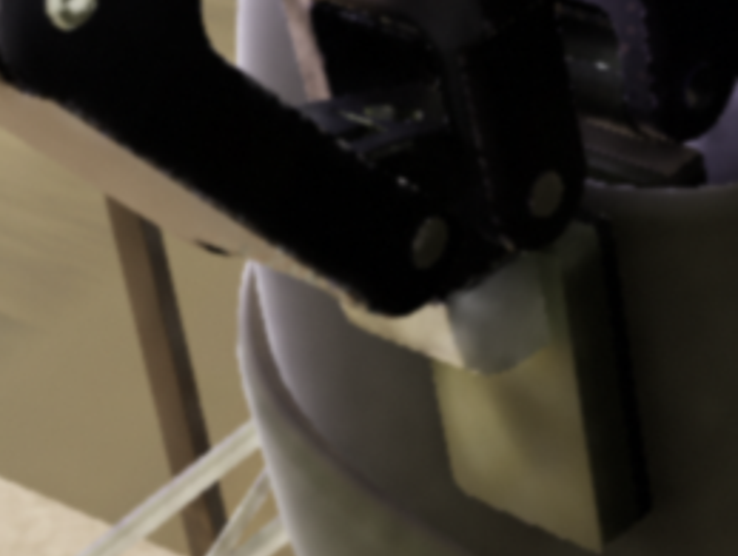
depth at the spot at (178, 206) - 25.4cm
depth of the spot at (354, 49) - 28.2cm
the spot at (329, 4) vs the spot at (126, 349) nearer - the spot at (329, 4)
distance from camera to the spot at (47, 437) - 151.0cm
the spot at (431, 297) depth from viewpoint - 26.5cm
